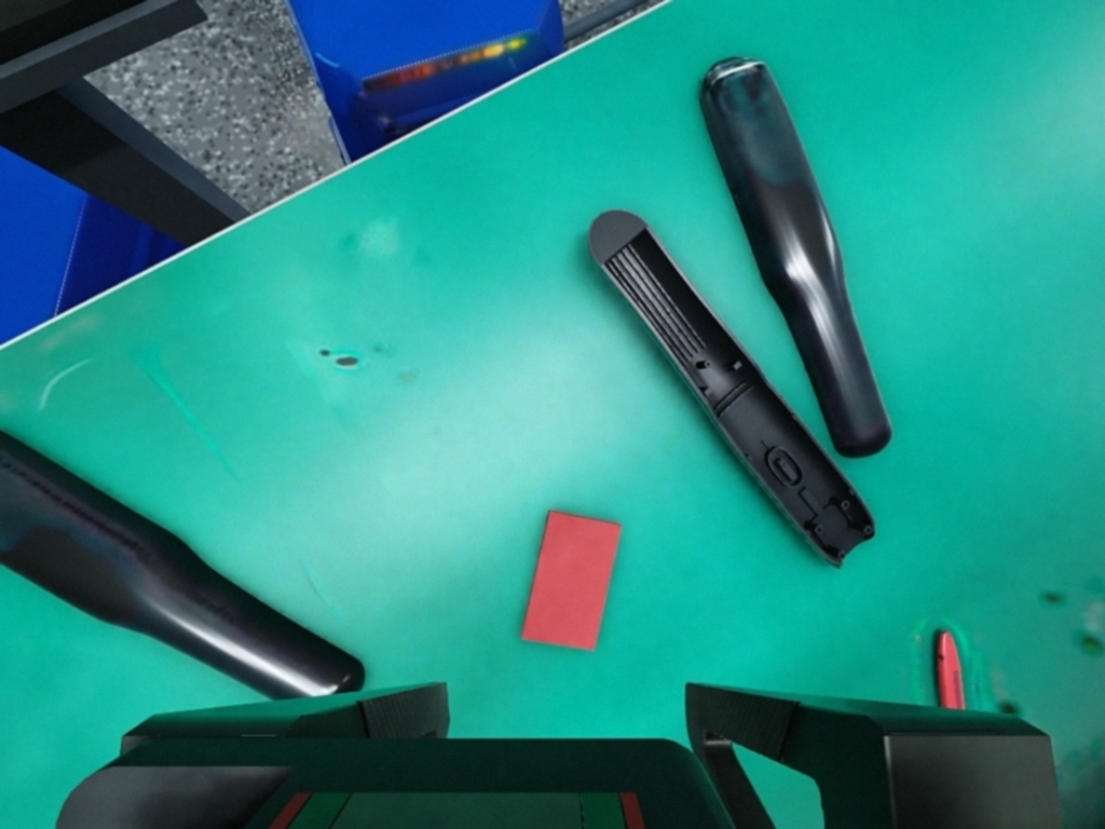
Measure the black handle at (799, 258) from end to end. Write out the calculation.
Actual span ≈ 22.7 cm
Edges: (725, 58), (873, 455)
Apparent span = √((873 − 725)² + (455 − 58)²) = 424 px
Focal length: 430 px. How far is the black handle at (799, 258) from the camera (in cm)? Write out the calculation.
Depth = focal length × actual span / apparent span = 430 × 22.7 / 424 = 23.0 cm
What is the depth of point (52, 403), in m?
0.197
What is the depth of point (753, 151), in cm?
22.3
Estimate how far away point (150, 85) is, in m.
1.016
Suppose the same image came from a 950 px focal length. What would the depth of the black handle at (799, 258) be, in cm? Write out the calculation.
Depth = focal length × actual span / apparent span = 950 × 22.7 / 424 = 50.9 cm
